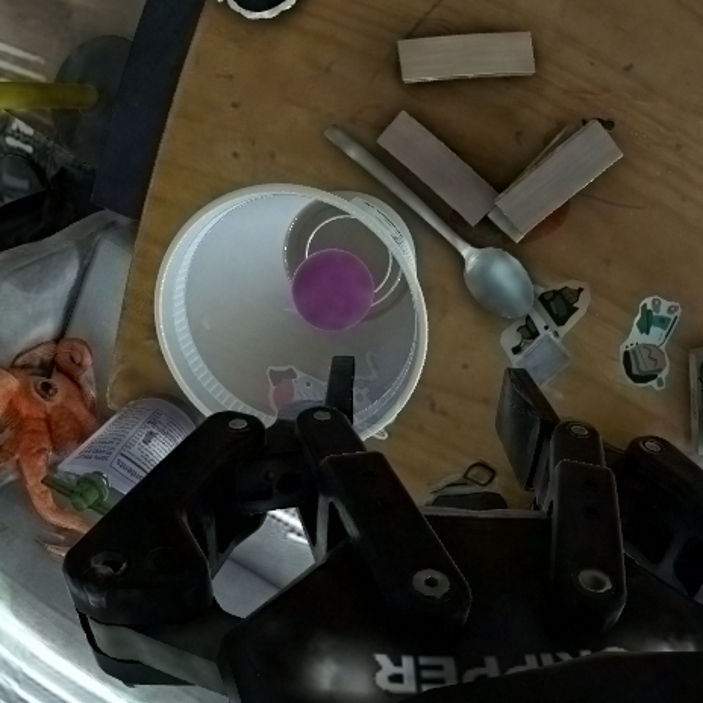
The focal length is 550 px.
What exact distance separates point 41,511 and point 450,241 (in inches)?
36.26

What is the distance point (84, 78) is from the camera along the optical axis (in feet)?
3.911

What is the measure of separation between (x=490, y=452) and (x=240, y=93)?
0.295m

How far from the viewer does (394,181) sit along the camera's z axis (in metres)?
0.316

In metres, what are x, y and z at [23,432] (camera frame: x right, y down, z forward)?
(-0.617, 0.146, 0.898)

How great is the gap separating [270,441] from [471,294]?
0.244 m

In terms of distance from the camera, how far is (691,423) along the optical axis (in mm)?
337

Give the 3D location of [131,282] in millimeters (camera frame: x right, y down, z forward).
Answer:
(-163, -53, 383)

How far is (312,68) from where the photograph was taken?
305 millimetres

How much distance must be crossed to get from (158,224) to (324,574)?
0.335 metres

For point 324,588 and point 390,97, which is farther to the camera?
point 390,97

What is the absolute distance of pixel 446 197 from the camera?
12.07 inches

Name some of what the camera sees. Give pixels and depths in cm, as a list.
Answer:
- wooden block (505,53): 26.9 cm
- purple ball (329,285): 30.2 cm
- spoon (499,278): 32.7 cm

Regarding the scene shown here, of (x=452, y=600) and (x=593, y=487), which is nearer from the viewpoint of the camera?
(x=452, y=600)

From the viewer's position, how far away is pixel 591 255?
0.314m

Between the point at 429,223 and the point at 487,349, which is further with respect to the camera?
the point at 487,349

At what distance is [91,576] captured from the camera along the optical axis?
0.231ft

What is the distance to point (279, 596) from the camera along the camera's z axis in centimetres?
7.5
